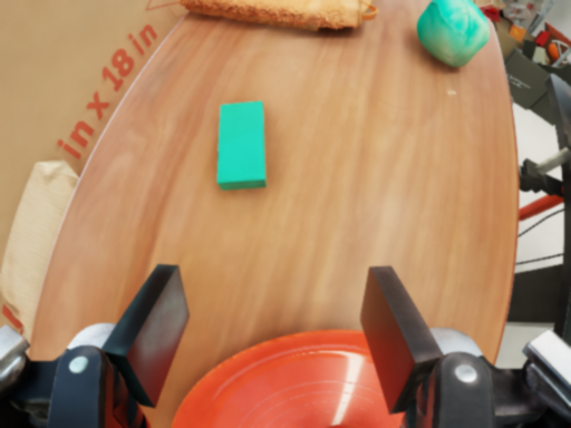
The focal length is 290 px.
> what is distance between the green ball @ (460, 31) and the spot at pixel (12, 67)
337 millimetres.
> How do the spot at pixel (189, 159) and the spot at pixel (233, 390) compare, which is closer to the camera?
The spot at pixel (233, 390).
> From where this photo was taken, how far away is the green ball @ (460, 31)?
164 millimetres.
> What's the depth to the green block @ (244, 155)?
172 millimetres.
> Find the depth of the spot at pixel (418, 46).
219 millimetres.
